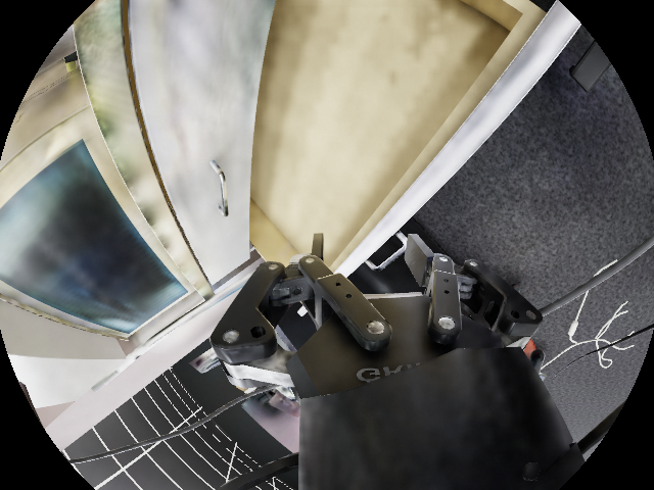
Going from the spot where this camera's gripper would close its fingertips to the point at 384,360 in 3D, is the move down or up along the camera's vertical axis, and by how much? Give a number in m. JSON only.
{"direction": "down", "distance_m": 0.039}

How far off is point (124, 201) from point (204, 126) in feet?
0.586

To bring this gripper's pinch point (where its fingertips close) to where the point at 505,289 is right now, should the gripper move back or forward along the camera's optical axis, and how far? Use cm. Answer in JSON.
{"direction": "back", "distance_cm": 7.9}

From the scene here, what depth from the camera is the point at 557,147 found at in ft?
1.355

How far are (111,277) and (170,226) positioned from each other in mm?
216

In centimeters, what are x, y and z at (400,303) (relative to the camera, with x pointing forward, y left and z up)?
(9.2, -3.1, -2.5)

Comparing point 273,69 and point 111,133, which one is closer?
point 111,133

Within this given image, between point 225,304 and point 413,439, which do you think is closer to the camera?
point 413,439

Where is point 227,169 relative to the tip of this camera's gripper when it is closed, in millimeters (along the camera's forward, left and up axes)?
(147, 178, 111)

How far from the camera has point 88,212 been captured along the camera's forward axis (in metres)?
0.202

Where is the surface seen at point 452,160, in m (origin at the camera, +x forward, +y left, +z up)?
(0.145, -0.091, 0.062)

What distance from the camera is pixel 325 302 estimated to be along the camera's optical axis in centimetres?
9.7

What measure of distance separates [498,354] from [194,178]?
0.344m

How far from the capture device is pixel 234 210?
1.378 feet

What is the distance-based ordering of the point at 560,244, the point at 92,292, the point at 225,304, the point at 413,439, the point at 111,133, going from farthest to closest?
the point at 225,304 → the point at 560,244 → the point at 92,292 → the point at 111,133 → the point at 413,439

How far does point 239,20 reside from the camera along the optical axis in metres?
0.137

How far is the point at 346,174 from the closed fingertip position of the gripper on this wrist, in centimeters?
24.3

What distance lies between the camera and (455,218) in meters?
0.857

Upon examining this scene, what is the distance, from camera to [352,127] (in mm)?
318

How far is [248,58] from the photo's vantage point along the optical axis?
186mm

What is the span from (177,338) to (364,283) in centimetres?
80.0

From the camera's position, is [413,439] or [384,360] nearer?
[413,439]

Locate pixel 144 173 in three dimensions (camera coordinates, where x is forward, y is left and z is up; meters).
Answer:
(0.197, 0.205, 0.081)

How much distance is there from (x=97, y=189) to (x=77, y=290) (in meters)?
0.241

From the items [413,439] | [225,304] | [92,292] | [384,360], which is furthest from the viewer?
[225,304]

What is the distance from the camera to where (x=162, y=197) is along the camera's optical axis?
0.813ft

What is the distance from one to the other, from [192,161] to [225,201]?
8.3cm
